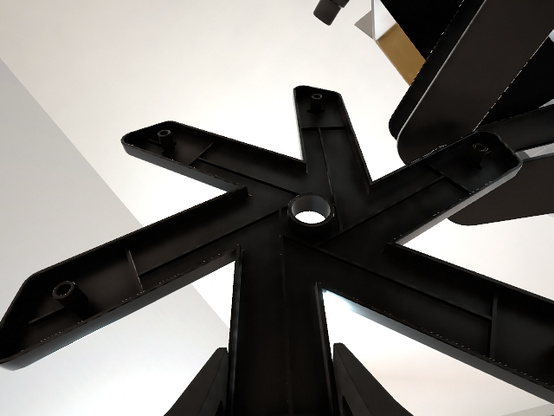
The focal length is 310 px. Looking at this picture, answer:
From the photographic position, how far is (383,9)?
1.799 feet

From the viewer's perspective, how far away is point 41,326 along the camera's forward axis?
0.399 ft

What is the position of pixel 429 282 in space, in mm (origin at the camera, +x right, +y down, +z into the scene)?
(64, 31, 130)

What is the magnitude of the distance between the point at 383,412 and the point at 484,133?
0.19 metres

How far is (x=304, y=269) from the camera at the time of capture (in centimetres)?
13.6

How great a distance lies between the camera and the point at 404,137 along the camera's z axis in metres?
0.26

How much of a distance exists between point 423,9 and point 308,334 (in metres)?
0.50

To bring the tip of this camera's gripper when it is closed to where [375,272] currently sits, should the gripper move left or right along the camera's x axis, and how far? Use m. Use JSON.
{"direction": "right", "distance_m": 0.040}

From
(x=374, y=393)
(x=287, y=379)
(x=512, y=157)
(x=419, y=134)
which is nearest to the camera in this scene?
(x=374, y=393)

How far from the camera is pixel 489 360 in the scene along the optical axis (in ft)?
0.34

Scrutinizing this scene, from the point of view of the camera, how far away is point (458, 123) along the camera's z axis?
240 millimetres

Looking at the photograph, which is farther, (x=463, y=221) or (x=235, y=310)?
(x=463, y=221)

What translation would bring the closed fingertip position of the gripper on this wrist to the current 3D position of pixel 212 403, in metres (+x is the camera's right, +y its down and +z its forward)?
(-0.018, -0.001, -0.025)

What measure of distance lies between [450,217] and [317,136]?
14.7 cm

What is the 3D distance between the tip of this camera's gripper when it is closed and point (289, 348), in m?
0.01

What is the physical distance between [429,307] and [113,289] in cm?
13.0

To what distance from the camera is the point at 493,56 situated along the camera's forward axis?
0.22 m

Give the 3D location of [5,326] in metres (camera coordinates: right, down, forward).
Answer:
(-0.101, 0.044, 0.116)

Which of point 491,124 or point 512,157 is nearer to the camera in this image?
point 512,157

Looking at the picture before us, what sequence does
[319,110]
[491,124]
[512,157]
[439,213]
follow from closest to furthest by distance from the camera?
[439,213] < [512,157] < [319,110] < [491,124]

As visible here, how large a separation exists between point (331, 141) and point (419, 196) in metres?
0.07

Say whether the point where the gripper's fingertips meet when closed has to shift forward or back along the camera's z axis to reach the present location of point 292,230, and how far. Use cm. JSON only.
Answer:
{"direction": "forward", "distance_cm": 4.6}

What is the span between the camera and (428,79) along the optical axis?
41.3 cm

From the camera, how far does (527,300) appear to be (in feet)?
0.39

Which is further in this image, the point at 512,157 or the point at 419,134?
the point at 419,134

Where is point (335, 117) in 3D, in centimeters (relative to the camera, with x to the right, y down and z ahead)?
(4.2, -6.5, 22.2)

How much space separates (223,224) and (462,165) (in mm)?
142
